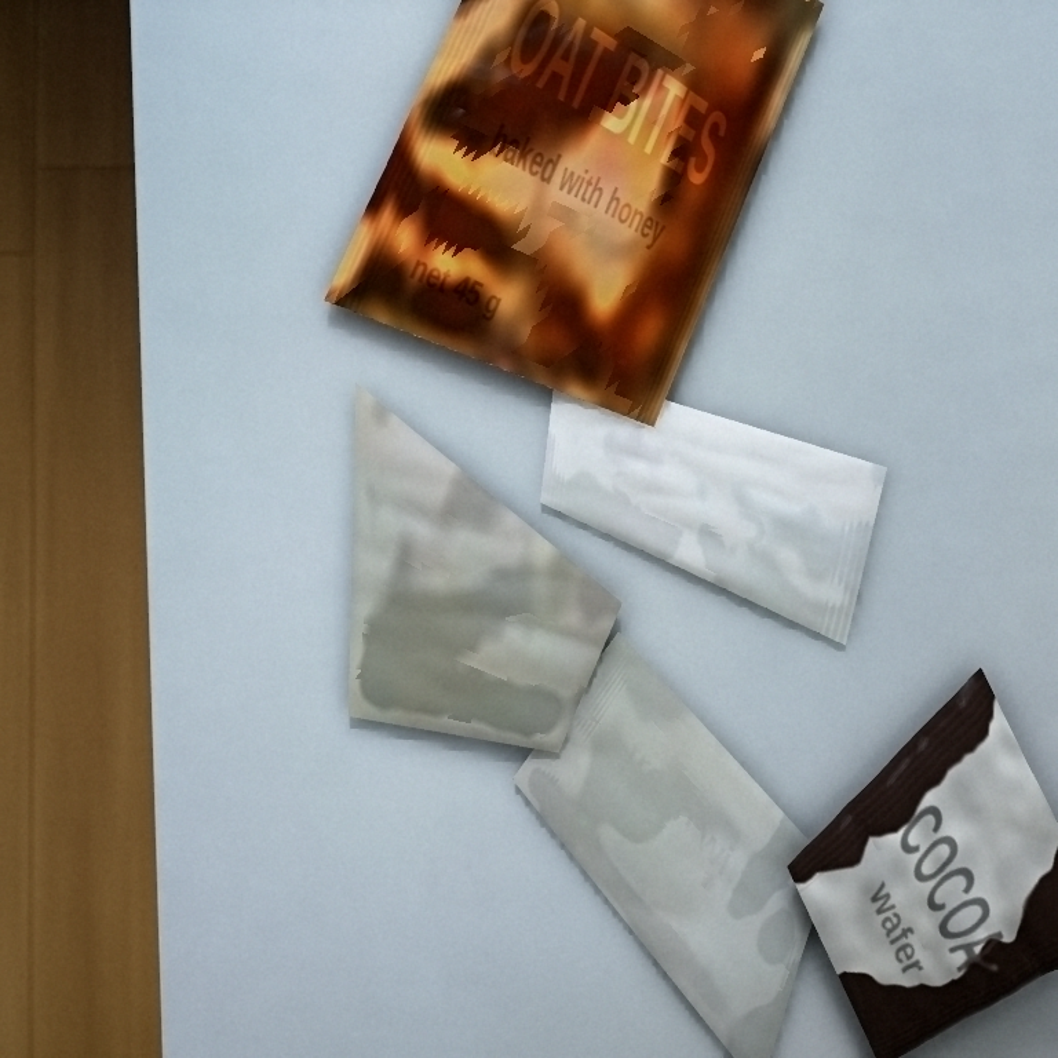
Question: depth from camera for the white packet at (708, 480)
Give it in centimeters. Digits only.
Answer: 46.9

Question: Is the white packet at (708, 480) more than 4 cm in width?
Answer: yes

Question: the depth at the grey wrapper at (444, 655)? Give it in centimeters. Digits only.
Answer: 45.0

